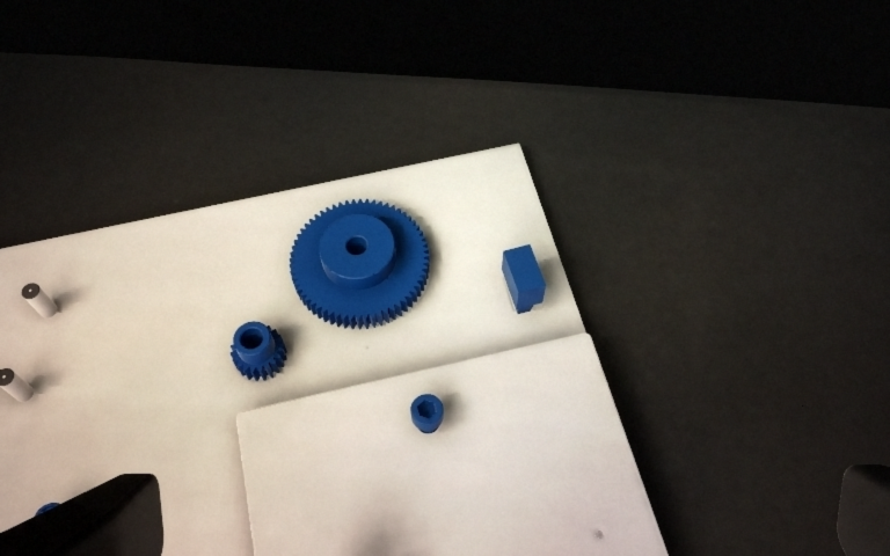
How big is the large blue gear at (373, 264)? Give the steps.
True size ≈ 6.2 cm
Edges: (289, 264), (429, 264)
Size in pixels = 429 - 289 = 140 px
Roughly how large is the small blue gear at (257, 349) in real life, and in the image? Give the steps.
True size ≈ 2.7 cm
Edges: (244, 323), (271, 377)
Size in pixels = √((271 - 244)² + (377 - 323)²) = 60 px
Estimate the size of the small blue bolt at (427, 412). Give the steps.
True size ≈ 1.5 cm
Edges: (427, 393), (427, 432)
Size in pixels = 432 - 393 = 39 px
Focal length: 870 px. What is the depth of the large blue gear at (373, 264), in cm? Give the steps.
Depth = focal length · true size / size in pixels = 870 · 6.2 / 140 = 38.5 cm
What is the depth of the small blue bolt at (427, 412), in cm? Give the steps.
Depth = focal length · true size / size in pixels = 870 · 1.5 / 39 = 33.5 cm
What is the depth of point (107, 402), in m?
0.367
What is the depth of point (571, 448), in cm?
34.1
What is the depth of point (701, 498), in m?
0.351
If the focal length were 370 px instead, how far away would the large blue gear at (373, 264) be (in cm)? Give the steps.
Depth = focal length · true size / size in pixels = 370 · 6.2 / 140 = 16.4 cm
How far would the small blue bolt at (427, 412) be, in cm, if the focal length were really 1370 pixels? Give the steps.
Depth = focal length · true size / size in pixels = 1370 · 1.5 / 39 = 52.7 cm
